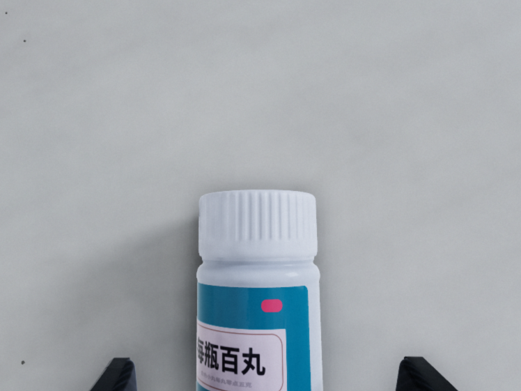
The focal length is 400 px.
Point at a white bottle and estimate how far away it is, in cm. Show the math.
Position in the image: (264, 330)
Endpoints: (196, 350), (321, 350)
Apparent size = 321 - 196 = 125 px
Actual size ~ 3.4 cm
Depth = focal length * actual size / apparent size = 400 * 3.4 / 125 = 10.9 cm
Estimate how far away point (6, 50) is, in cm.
15.1
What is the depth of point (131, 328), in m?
0.135
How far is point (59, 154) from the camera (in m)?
0.145
